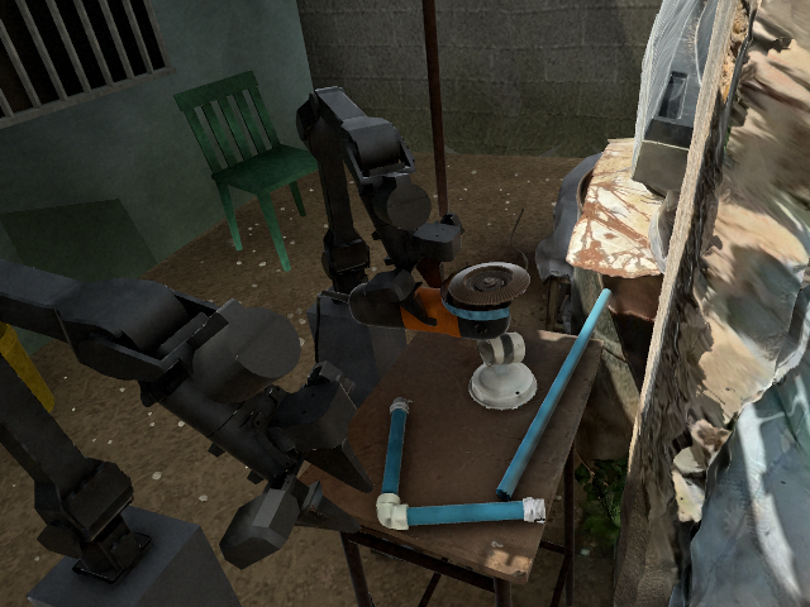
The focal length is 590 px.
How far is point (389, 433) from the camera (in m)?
0.895
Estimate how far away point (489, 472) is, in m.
0.822
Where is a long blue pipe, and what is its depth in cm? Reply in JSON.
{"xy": [554, 396], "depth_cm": 91.5}
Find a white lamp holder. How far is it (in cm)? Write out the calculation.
Position in the image: (496, 386)
Opposite edges: (469, 381), (526, 366)
Size in the image = √((526 - 469)² + (381 - 366)²) = 59 px
Actual size ≈ 9.8 cm
Depth = focal length · actual size / size in the image = 590 · 9.8 / 59 = 98.0 cm
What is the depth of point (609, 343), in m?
1.416
